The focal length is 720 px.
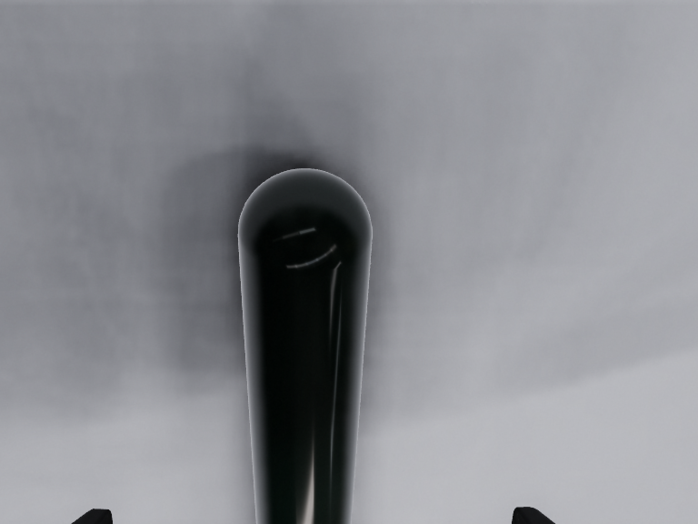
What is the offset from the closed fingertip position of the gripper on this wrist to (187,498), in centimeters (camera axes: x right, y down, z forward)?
(-2.6, 0.5, 3.4)

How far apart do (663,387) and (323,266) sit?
0.073 meters

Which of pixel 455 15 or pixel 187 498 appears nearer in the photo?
pixel 455 15

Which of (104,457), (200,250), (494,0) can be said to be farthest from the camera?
(104,457)

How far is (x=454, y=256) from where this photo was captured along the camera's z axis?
4.26 inches

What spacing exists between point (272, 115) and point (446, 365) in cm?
5.3

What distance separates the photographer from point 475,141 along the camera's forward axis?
9.7 centimetres

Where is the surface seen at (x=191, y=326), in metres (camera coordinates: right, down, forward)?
(-0.025, 0.010, 0.115)

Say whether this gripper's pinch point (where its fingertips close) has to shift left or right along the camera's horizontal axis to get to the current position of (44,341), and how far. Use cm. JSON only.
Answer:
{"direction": "left", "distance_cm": 4.4}

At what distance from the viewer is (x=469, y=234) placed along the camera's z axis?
0.106 m

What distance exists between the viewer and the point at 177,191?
0.326 ft

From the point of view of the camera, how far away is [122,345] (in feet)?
0.383

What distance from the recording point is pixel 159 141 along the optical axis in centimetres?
9.5

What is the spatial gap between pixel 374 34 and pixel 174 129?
0.029 m

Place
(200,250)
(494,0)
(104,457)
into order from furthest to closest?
(104,457)
(200,250)
(494,0)

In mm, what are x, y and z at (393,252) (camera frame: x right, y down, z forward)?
(7, -1, 107)

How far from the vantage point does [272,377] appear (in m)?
0.097

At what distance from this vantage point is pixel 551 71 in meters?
0.091

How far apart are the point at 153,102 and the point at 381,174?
1.24 inches

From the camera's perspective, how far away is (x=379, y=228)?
0.105 metres

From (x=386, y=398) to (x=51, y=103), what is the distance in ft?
0.238

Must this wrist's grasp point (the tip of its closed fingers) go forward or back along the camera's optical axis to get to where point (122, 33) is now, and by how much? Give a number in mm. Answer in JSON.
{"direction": "back", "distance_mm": 23}

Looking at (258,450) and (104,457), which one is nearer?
(258,450)

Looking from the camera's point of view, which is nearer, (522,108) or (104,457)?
(522,108)

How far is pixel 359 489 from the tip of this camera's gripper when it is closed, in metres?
0.035

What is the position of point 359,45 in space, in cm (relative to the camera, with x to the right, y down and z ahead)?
(0.1, -2.6, 8.8)

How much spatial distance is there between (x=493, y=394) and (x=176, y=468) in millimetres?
61
